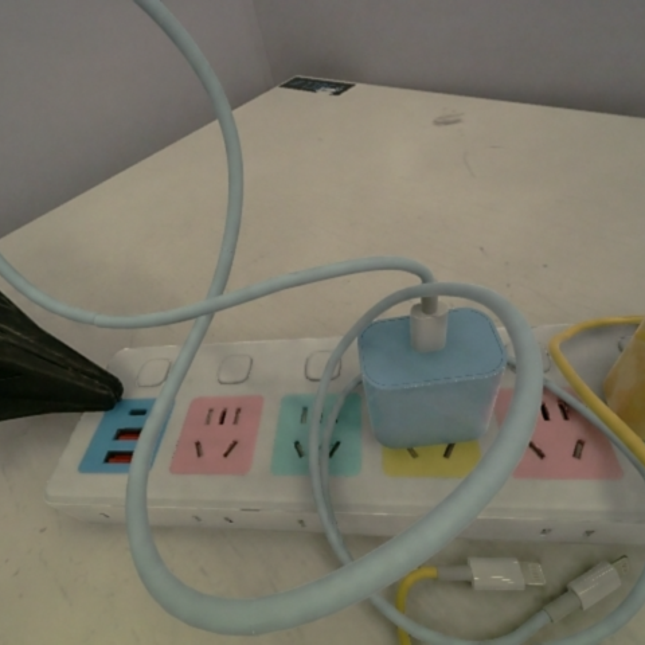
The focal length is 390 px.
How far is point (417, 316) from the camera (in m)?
0.106
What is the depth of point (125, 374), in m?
0.193
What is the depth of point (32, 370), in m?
0.152
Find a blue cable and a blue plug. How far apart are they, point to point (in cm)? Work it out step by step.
Blue cable: at (277, 613), depth ≈ 3.7 cm
Blue plug: at (414, 364), depth ≈ 11.5 cm
Offset in the image plane ≈ 3.5 cm
Depth offset = 11.5 - 3.7 = 7.8 cm
Total distance = √(offset in the image plane² + depth offset²) = √(3.5² + 7.8²) = 8.5 cm
